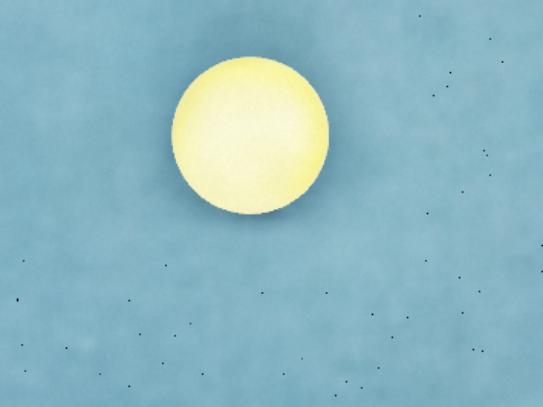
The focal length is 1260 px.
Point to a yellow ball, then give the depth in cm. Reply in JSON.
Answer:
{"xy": [234, 124], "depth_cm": 38.6}

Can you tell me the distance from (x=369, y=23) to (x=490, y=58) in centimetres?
4.3

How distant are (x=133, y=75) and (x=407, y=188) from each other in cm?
10.3

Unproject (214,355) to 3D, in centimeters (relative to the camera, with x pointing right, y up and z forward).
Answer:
(-2.0, -5.4, 44.7)

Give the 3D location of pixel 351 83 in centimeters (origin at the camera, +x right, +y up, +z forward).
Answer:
(2.7, 4.1, 43.6)

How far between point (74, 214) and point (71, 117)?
0.113 ft

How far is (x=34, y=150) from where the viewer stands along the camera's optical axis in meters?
0.44

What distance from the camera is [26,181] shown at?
43.7cm

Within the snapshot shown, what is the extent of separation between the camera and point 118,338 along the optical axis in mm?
445

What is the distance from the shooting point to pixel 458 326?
448 mm

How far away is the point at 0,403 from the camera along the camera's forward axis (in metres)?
0.45

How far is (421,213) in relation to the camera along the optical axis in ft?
1.45

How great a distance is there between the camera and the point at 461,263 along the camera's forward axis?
445mm

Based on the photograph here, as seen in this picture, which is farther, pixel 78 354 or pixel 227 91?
pixel 78 354

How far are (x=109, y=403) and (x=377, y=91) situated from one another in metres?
0.14

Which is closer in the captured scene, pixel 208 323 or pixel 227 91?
pixel 227 91

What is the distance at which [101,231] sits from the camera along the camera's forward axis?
44.0 cm
